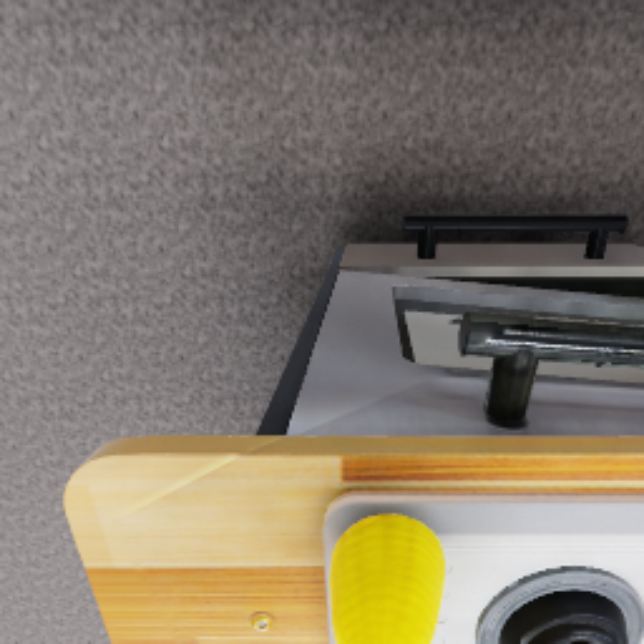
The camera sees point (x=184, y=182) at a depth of 659 millimeters.
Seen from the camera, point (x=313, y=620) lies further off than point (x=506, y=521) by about 25 millimeters.
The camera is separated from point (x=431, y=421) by 179 millimeters.
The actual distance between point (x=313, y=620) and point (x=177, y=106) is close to 588 millimeters.
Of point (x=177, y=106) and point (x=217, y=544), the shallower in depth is point (x=217, y=544).
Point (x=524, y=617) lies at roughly 122 millimeters from the camera.
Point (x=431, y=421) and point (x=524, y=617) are 73 millimeters apart.
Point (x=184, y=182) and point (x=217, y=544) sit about 559 millimeters from each other.
